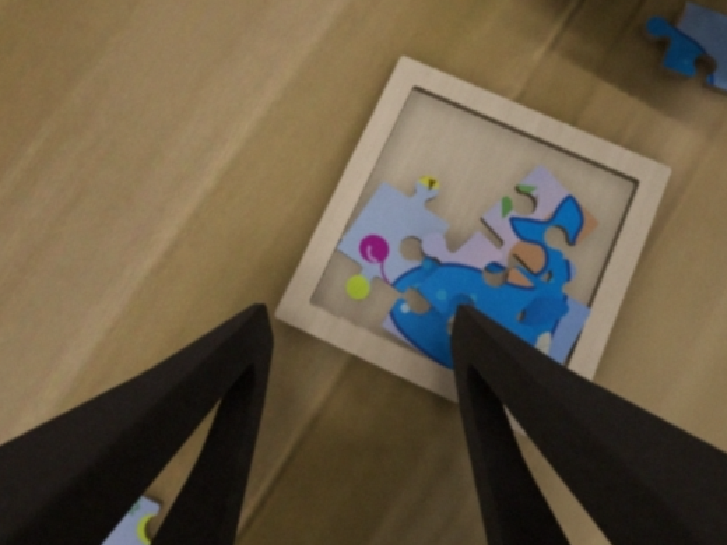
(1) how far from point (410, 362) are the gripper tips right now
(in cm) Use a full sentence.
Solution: Measured from the fingertips, point (410, 362) is 3.5 centimeters away.
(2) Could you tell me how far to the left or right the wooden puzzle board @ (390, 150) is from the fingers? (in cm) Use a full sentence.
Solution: To be in line with the wooden puzzle board, the fingertips should slide 1.1 centimeters right.
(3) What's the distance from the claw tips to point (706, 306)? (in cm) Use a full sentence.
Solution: Point (706, 306) sits 13.1 centimeters from the gripper's fingertips.
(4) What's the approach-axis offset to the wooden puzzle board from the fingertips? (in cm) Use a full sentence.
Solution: Projected onto the approach axis, the distance from the fingertips to the wooden puzzle board comes to 6.5 centimeters.
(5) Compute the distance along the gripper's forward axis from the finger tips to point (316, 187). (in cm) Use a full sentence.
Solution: Projected onto the approach axis, the distance from the fingertips to point (316, 187) comes to 5.9 centimeters.
